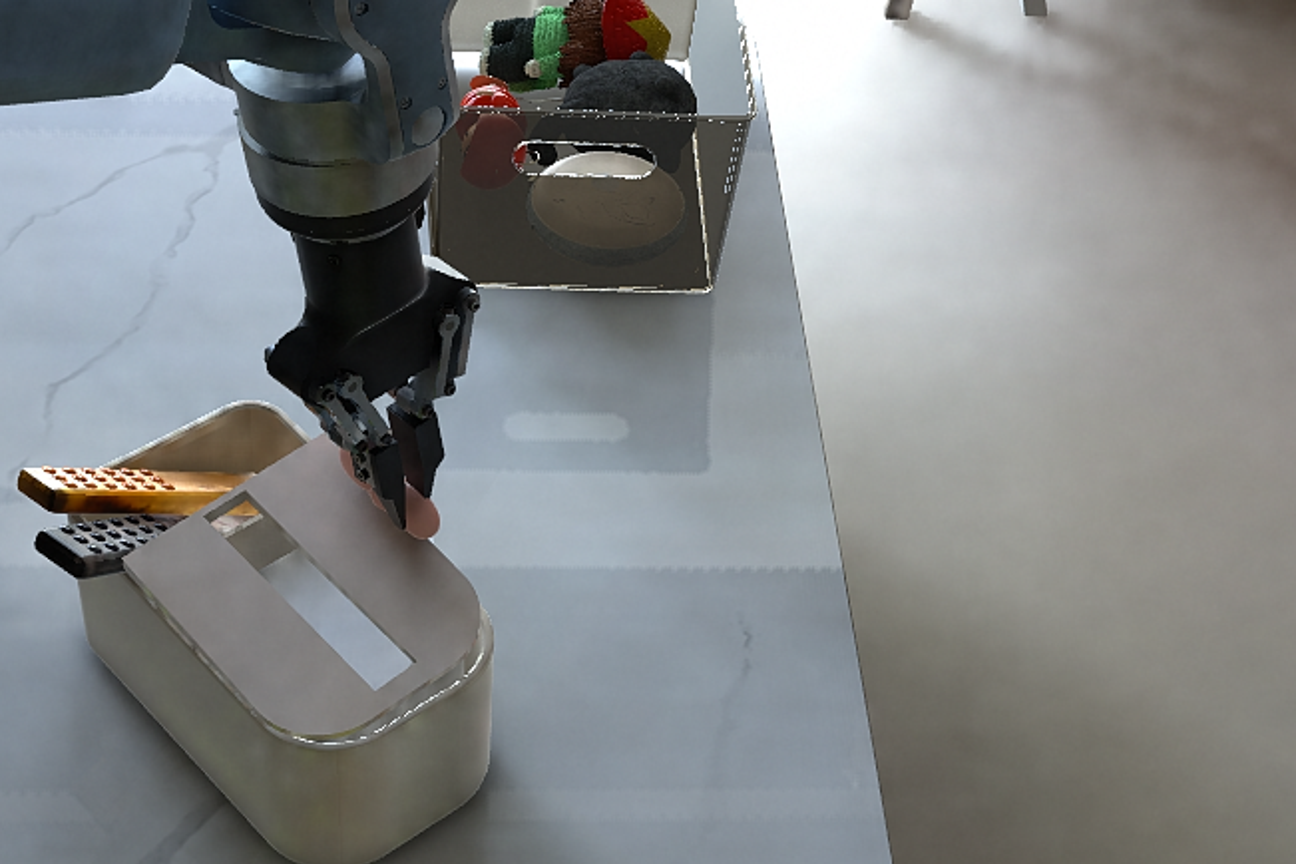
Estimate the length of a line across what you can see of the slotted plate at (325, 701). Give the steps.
Real size ≈ 11.8 cm
Opposite edges: (211, 662), (439, 521)
Size in pixels = √((439 − 211)² + (662 − 521)²) = 268 px
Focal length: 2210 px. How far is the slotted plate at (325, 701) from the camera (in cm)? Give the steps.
Depth = focal length × real size / size in pixels = 2210 × 11.8 / 268 = 97.3 cm
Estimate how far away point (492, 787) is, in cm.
110.1
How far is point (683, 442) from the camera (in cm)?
128.9
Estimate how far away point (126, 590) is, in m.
1.05
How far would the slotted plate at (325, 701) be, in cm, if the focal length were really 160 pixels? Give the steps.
Depth = focal length × real size / size in pixels = 160 × 11.8 / 268 = 7.0 cm
